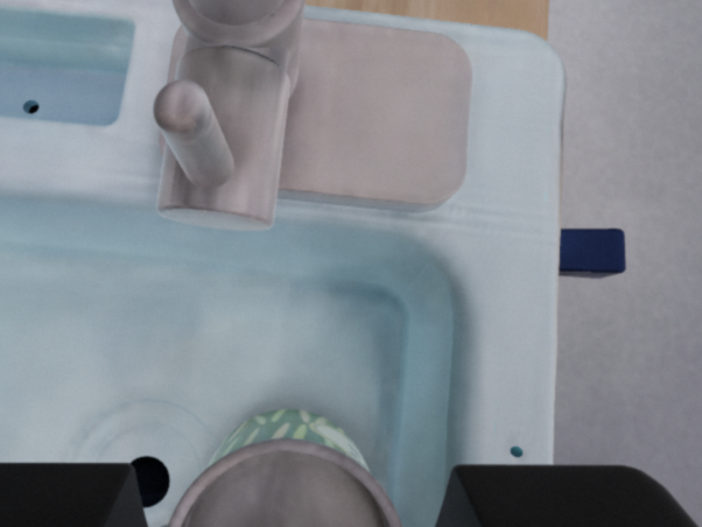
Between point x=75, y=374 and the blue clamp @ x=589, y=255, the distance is 19.9 centimetres.
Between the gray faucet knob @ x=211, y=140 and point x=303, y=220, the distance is 7.8 centimetres.
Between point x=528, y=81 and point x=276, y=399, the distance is 14.1 centimetres.
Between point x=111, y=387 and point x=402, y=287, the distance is 11.6 centimetres.
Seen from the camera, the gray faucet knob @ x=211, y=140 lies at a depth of 8.0 centimetres.
